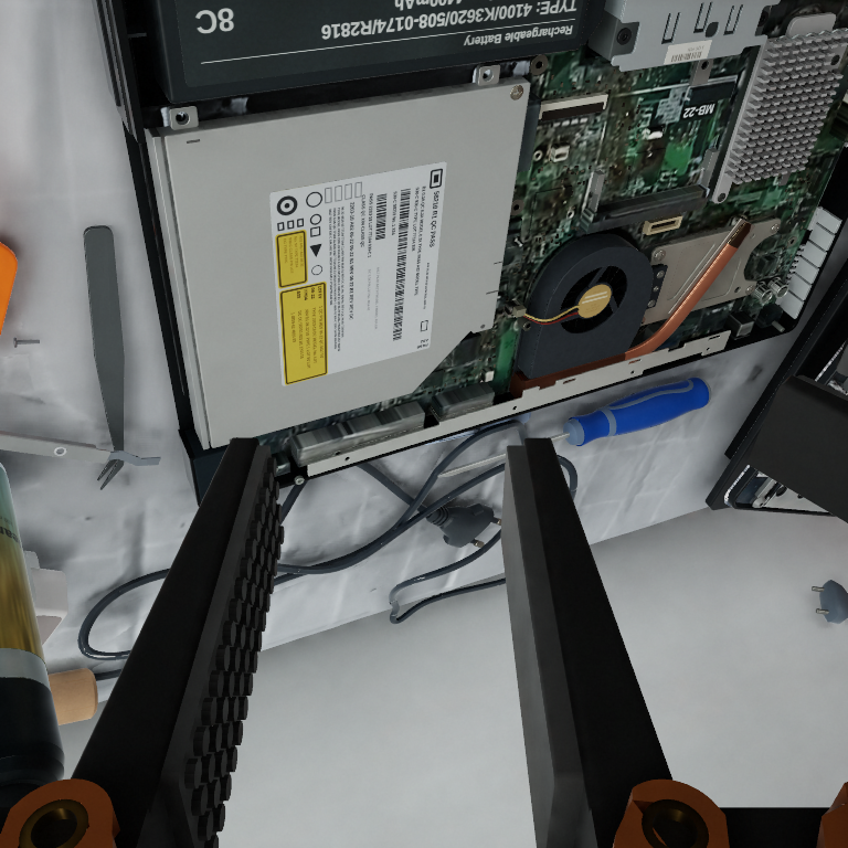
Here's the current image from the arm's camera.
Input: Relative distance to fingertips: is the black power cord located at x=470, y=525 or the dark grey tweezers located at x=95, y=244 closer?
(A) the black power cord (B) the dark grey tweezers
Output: (B)
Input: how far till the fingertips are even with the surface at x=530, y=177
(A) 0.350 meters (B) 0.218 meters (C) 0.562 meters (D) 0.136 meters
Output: (B)
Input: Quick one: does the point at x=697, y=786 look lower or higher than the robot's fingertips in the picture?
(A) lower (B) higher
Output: (A)
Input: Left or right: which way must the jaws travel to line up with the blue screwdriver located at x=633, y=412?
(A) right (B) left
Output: (A)
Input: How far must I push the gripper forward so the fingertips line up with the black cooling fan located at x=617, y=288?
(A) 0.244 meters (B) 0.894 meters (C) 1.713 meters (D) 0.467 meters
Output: (A)
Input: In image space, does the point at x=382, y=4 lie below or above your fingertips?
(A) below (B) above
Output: (B)
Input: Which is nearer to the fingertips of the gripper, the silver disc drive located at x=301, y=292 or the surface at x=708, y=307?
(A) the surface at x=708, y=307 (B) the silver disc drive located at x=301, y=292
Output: (B)
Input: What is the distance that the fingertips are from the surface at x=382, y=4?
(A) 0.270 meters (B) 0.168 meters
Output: (B)
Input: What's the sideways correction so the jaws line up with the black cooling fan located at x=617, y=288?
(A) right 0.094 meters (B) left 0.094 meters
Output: (A)
